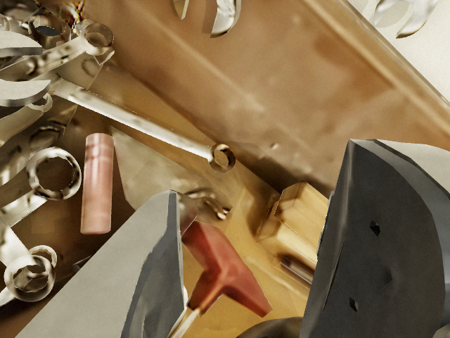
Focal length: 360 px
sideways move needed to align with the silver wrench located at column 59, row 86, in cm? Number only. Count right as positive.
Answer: -12.2
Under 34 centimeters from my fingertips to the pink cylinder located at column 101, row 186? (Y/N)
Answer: Y
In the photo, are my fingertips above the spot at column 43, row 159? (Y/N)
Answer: N
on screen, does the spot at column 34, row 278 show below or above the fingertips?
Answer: below
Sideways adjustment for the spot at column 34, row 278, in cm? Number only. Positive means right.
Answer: -11.5
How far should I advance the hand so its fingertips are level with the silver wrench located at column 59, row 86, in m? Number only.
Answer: 0.177
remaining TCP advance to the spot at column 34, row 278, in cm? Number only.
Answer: 7.0
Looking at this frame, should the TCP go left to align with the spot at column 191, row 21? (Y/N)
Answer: Y
